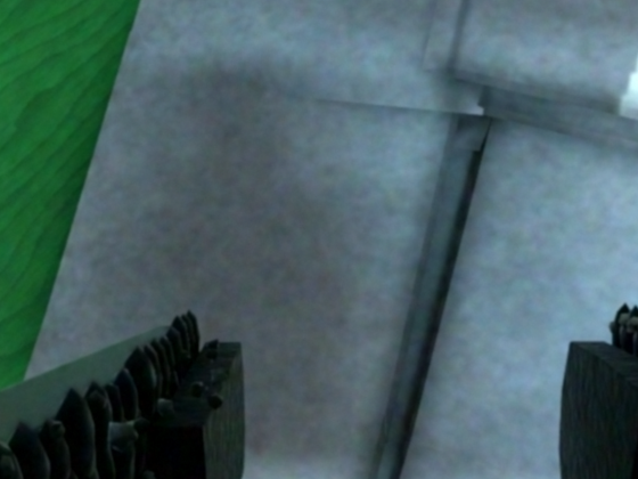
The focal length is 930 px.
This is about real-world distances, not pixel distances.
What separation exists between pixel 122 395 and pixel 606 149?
15.0 cm

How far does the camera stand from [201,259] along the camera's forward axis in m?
0.199

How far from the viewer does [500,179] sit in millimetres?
187

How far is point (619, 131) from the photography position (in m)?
0.179

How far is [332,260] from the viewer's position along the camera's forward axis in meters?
0.191

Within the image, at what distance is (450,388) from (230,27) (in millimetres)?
94

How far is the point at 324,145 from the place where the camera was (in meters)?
0.198

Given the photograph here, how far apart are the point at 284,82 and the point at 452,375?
0.241ft

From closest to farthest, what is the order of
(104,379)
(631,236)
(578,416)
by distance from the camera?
(104,379)
(578,416)
(631,236)

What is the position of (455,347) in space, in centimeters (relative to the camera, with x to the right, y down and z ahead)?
(2.6, 2.1, 18.0)

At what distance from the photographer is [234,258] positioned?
0.646 feet

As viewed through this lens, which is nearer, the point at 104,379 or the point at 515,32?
the point at 104,379

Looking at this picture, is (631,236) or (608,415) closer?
(608,415)

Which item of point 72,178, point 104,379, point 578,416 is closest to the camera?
point 104,379

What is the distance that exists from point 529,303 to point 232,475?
118mm

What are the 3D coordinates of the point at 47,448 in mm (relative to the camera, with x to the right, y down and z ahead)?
(-12, 9, 40)

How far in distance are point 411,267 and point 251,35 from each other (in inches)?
2.56

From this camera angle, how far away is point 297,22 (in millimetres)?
206

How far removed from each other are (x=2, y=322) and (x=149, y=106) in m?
0.060

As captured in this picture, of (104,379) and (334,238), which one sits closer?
(104,379)

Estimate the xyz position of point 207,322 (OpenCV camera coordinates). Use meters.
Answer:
(-0.023, 0.017, 0.195)

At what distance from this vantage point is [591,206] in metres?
0.181

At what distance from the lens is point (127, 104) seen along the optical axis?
21.4 cm
